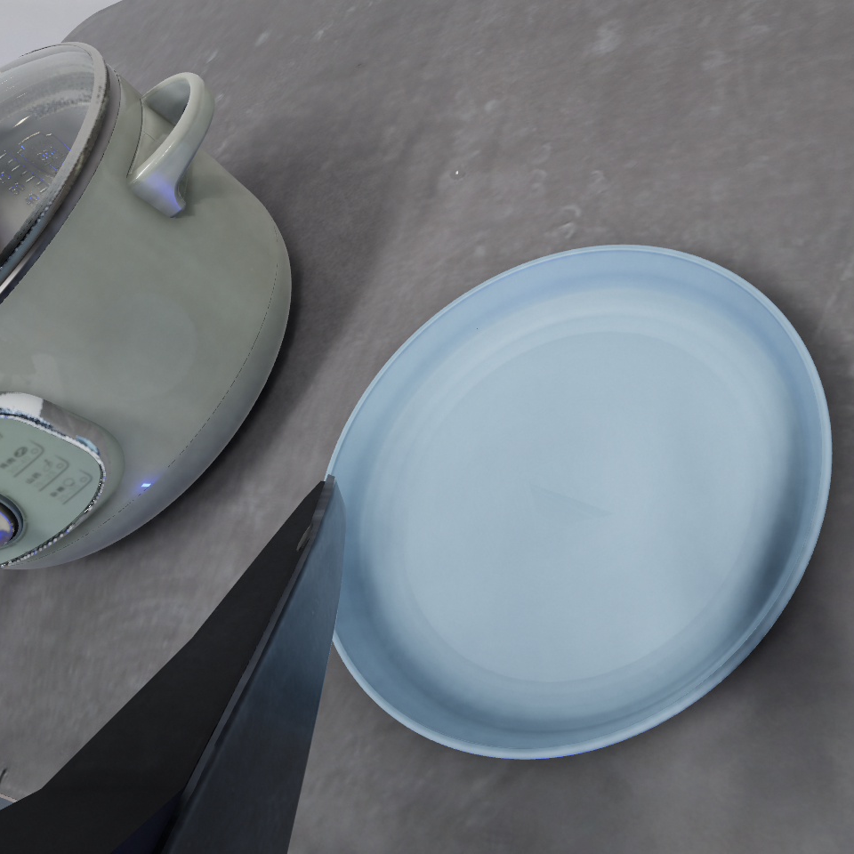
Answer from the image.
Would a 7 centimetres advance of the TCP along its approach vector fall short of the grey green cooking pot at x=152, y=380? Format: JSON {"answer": true}
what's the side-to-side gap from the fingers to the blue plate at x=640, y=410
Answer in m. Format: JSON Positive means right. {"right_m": 0.031}
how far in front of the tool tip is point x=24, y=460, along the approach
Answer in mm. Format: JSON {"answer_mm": 117}
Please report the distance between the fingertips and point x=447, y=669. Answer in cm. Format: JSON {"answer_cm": 16.3}
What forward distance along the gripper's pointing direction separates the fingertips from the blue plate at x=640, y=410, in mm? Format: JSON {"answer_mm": 123}
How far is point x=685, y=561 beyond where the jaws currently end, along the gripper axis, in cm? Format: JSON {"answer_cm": 6.0}
